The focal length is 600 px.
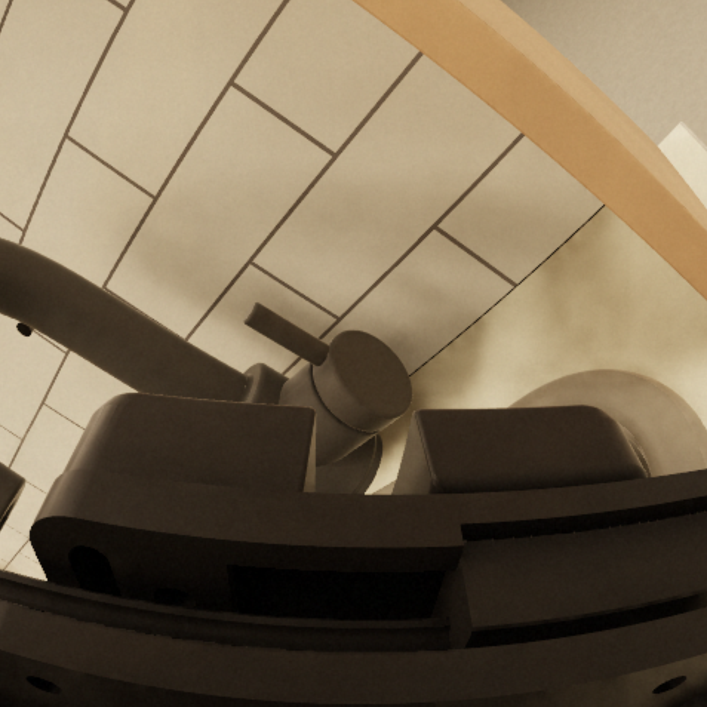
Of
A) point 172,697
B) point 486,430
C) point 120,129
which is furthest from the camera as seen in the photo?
point 120,129

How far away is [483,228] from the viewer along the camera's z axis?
17.7cm

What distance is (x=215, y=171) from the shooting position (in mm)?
172

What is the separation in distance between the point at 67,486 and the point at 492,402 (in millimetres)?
145

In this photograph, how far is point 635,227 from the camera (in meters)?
0.089

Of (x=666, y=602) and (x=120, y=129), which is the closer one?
(x=666, y=602)

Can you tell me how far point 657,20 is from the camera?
1.387 metres

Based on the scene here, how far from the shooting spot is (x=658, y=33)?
53.42 inches

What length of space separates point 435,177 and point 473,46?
0.315 feet

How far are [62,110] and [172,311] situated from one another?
3.29 inches

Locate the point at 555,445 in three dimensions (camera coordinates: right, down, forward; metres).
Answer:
(0.017, 0.009, 0.050)

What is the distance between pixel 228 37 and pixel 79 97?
0.179 feet

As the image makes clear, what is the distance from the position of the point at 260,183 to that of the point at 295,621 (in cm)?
15.2

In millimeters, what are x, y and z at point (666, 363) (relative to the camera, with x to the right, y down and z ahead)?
(69, 6, 122)

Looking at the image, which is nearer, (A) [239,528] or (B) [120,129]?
(A) [239,528]

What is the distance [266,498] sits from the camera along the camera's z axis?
0.042 meters

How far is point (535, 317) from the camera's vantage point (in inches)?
6.85

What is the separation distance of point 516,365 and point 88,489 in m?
0.147

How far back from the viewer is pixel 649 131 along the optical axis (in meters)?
1.243

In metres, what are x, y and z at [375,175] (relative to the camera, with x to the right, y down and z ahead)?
(0.007, -0.052, 0.168)

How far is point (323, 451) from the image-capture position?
18.9 cm

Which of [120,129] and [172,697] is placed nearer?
[172,697]

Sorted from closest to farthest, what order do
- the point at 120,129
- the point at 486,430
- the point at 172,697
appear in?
the point at 172,697 < the point at 486,430 < the point at 120,129
